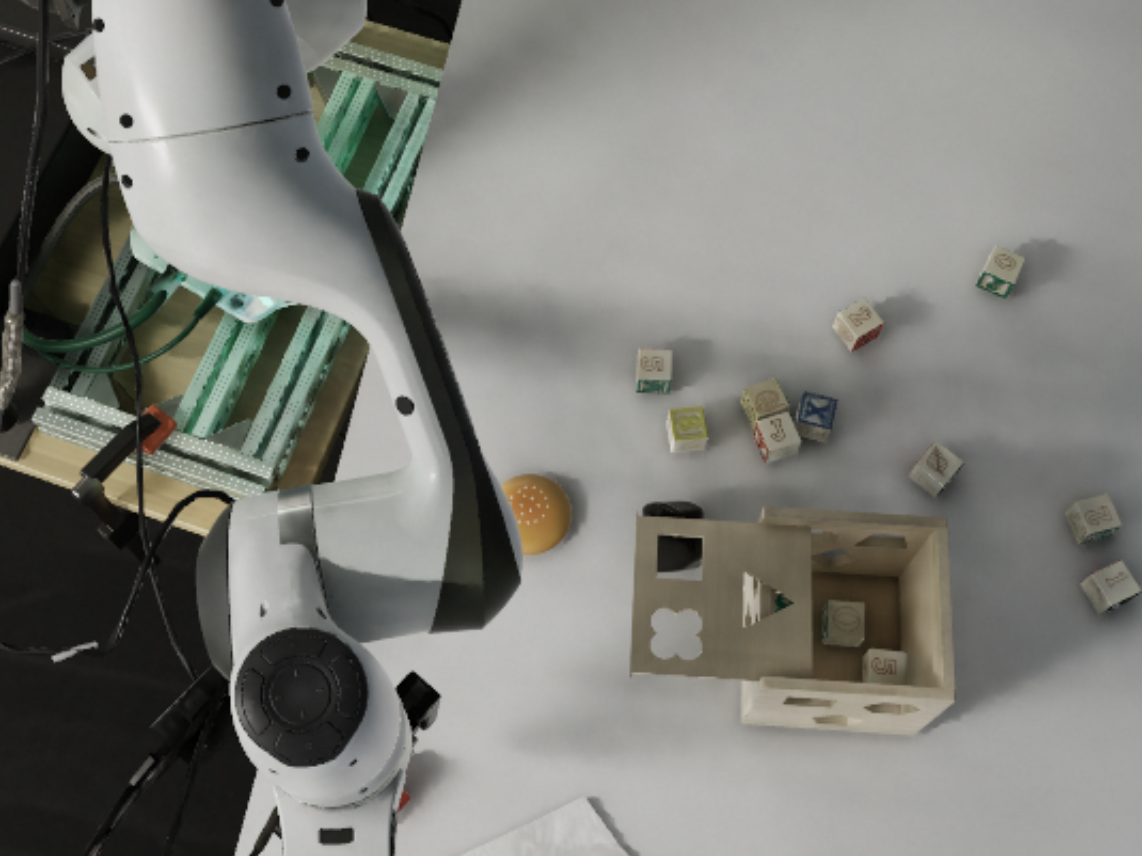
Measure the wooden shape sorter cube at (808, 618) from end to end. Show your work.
Real size: about 23.6 cm
Edges: (632, 607), (951, 627)
Size in the image = sqrt((951 - 632)^2 + (627 - 607)^2) = 320 px
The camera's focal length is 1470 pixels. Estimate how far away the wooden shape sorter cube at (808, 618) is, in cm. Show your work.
Depth = focal length * real size / size in the image = 1470 * 23.6 / 320 = 108.4 cm
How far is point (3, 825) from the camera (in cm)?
221.5
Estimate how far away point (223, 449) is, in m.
1.403
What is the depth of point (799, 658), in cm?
109.4
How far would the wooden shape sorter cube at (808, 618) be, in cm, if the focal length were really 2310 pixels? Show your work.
Depth = focal length * real size / size in the image = 2310 * 23.6 / 320 = 170.4 cm
